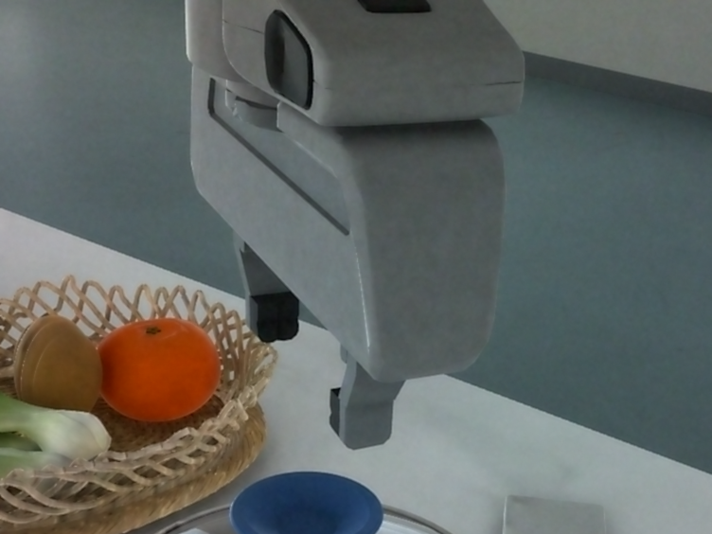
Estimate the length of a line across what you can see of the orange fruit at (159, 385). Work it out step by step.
True size ~ 6.7 cm
Endpoints: (156, 319), (162, 421)
Size in pixels = sqrt((162 - 156)**2 + (421 - 319)**2) = 102 px
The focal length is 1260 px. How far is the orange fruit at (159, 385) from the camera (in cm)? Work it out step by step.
Depth = focal length * true size / size in pixels = 1260 * 6.7 / 102 = 82.8 cm
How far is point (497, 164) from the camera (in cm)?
37.1
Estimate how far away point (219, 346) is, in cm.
85.0
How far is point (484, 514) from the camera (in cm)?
76.9
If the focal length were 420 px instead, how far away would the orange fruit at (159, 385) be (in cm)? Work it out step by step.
Depth = focal length * true size / size in pixels = 420 * 6.7 / 102 = 27.6 cm
